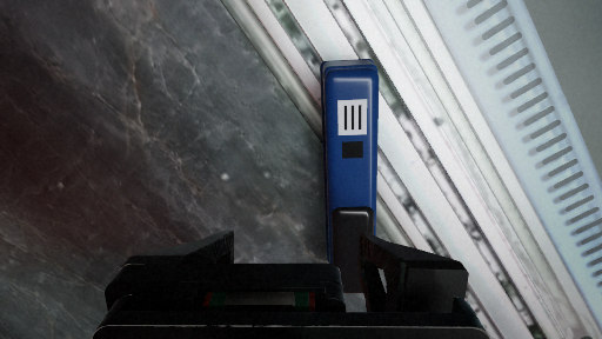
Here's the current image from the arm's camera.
The spot at pixel [82, 31] — depth? A rough figure will do. Use a full sentence. -> The camera depth at the spot at pixel [82, 31] is 25 centimeters.
Say the depth of the spot at pixel [367, 213]. A rough figure will do. Use a full sentence. -> The image puts the spot at pixel [367, 213] at a depth of 23 centimeters.
For this image, determine the depth of the spot at pixel [453, 338]. A rough figure will do. Use a full sentence. -> The distance between the lens and the spot at pixel [453, 338] is 10 centimeters.
The spot at pixel [374, 34] is how far from the camera? A rough figure will do. Use a full sentence. -> The distance between the lens and the spot at pixel [374, 34] is 24 centimeters.
Say whether the spot at pixel [363, 246] sits closer to the lens than the spot at pixel [164, 158] does. -> Yes.
